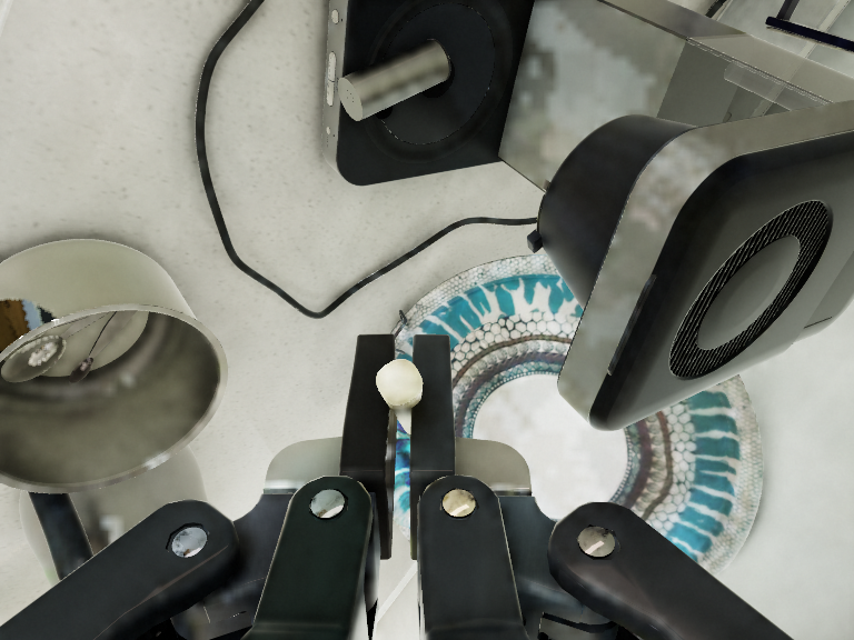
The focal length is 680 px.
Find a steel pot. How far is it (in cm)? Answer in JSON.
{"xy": [85, 422], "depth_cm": 55.7}
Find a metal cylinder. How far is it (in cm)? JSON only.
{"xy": [419, 68], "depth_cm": 49.8}
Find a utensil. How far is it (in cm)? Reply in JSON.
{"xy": [403, 389], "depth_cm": 9.6}
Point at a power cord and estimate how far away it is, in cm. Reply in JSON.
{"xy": [212, 203], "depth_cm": 51.1}
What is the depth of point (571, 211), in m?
0.39
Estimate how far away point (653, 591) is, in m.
0.08
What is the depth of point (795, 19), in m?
0.71
